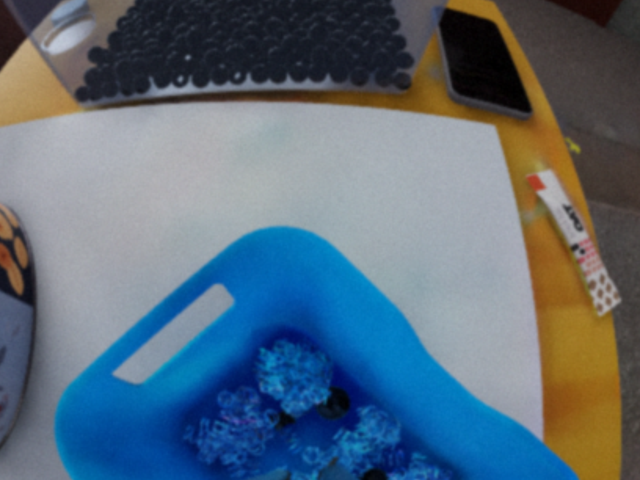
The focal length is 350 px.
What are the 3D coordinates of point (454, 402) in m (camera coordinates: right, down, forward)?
(0.043, 0.053, 0.099)

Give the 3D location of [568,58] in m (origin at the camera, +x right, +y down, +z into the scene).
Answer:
(1.071, -0.807, 1.113)

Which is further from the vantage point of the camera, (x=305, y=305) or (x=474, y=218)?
(x=474, y=218)

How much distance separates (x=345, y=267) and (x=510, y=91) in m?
0.239

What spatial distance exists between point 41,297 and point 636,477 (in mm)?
1139

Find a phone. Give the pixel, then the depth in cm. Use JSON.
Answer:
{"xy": [468, 68], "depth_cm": 24.7}

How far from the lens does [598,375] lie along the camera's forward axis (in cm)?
15.7

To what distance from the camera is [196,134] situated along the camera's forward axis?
0.207 meters

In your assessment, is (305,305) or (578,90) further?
(578,90)

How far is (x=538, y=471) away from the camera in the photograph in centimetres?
8.5

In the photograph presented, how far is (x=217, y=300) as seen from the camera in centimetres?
16.4

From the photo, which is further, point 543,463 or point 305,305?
point 305,305

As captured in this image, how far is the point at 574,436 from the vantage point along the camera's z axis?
142 millimetres

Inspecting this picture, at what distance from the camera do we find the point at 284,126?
8.31 inches

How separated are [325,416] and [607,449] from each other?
184mm

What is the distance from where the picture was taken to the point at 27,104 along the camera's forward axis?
23.2cm

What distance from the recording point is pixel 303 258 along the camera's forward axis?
0.371 ft

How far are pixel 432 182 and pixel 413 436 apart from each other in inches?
5.52
